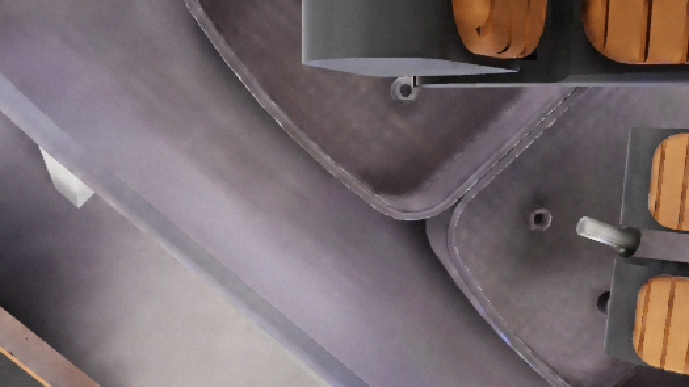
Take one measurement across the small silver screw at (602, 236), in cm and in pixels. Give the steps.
Physical size ≈ 1.3 cm
Endpoints: (576, 230), (640, 245)
Apparent size = sqrt((640 - 576)^2 + (245 - 230)^2) = 66 px
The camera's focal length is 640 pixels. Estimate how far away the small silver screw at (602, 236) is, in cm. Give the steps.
Depth = focal length * physical size / apparent size = 640 * 1.3 / 66 = 12.6 cm
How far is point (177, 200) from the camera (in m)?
0.136
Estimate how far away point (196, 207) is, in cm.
13.7
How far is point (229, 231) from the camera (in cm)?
13.9
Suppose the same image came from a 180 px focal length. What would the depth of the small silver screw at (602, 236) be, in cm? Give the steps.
Depth = focal length * physical size / apparent size = 180 * 1.3 / 66 = 3.5 cm
